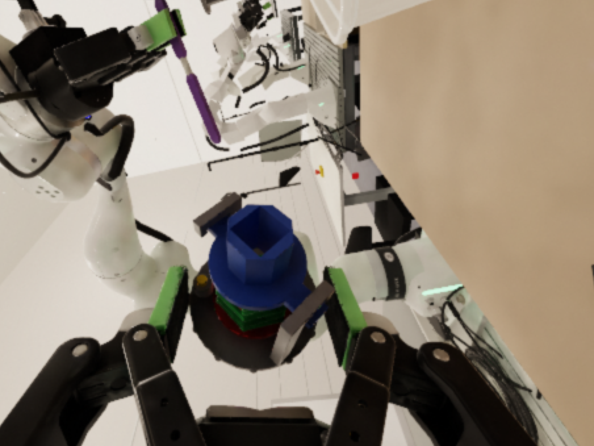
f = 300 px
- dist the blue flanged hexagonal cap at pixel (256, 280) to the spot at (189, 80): 9.9 inches
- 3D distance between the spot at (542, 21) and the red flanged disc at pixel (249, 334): 11.4 inches
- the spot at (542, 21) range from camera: 9.5 inches
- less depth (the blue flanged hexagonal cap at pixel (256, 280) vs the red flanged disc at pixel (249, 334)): The blue flanged hexagonal cap
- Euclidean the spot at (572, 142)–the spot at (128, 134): 20.4 inches
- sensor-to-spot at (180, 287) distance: 5.0 inches
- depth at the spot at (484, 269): 15.1 inches
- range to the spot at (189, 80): 10.8 inches
